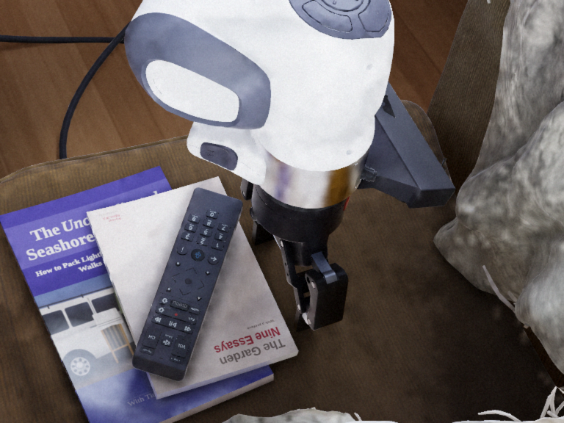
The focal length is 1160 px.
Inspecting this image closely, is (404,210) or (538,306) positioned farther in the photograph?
(404,210)

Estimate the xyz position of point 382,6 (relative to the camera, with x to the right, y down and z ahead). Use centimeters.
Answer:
(6.4, -13.0, 74.0)

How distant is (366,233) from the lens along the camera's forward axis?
41.25 inches

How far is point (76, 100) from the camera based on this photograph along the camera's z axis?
175.3 centimetres

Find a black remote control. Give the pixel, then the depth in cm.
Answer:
[165,322], 93.9 cm

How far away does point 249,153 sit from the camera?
0.831 metres

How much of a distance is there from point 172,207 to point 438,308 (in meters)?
0.251

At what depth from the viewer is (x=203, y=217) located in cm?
99.8

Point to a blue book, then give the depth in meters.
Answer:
(78, 281), 0.982 meters

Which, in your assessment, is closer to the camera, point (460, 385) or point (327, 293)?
point (327, 293)

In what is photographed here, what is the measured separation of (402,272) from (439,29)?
37.42 inches

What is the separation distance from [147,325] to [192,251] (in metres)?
0.079

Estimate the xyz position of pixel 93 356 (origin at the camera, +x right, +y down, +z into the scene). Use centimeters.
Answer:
(-15.3, 11.8, 94.4)

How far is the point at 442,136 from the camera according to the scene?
118.7 cm

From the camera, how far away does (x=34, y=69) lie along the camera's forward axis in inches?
71.19

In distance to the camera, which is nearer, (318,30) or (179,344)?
(318,30)

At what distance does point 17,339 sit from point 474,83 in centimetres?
47.7

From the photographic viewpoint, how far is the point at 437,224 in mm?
1066

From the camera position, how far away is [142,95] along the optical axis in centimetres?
178.4
